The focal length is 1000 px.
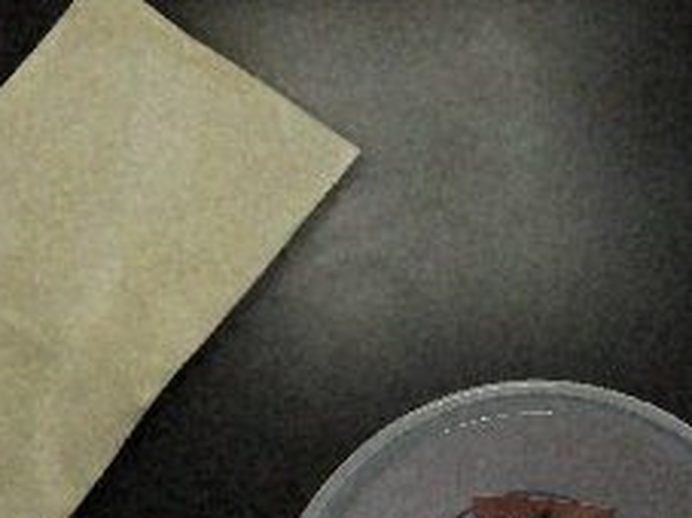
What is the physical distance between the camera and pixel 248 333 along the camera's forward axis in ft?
0.981

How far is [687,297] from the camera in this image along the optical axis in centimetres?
28.0

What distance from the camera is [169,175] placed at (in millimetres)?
314

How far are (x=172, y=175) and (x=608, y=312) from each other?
0.451 feet

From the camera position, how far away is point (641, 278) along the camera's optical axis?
0.929 feet

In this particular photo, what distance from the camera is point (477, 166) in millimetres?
301

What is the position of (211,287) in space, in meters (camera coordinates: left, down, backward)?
(0.038, 0.008, -0.301)

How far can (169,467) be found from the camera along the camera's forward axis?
0.293 m

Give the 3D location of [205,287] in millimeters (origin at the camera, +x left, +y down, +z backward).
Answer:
(40, 8, -302)

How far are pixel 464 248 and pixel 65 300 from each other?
4.66 inches

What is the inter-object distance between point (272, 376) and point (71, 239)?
75 millimetres

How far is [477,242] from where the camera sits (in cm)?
29.5

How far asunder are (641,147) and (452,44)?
0.068 m

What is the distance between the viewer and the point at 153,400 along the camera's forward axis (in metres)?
0.295

